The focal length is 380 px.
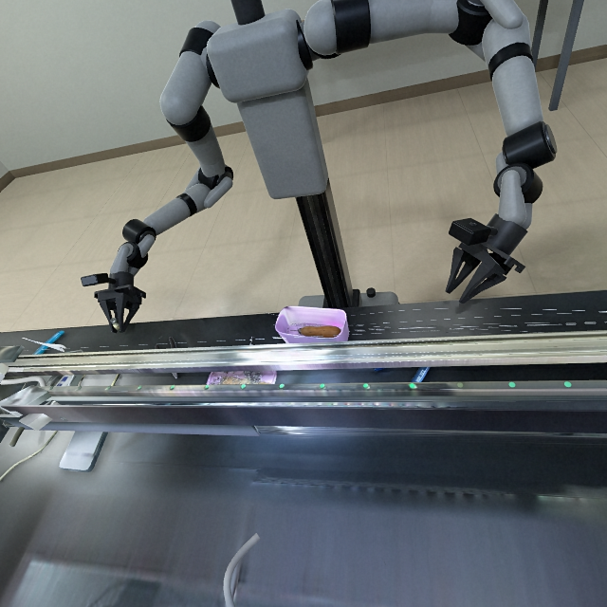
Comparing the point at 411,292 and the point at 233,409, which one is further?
the point at 411,292

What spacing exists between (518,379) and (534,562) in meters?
0.259

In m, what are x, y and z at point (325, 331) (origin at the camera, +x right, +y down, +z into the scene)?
(0.044, 0.055, 0.741)

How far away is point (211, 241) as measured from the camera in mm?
2654

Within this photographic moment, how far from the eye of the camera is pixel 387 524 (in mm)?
533

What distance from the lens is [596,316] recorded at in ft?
2.172

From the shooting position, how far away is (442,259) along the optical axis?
79.42 inches

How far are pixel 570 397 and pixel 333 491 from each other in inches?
13.81

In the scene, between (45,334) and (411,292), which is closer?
(45,334)

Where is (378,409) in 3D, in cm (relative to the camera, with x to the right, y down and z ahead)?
(9.5, 13.3, 47.1)

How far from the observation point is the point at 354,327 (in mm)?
773

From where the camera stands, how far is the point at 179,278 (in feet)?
8.087

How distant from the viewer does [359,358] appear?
60.7 cm

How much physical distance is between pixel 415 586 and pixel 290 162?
897mm

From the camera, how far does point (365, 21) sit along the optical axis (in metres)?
0.651

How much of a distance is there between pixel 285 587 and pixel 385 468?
0.698 ft
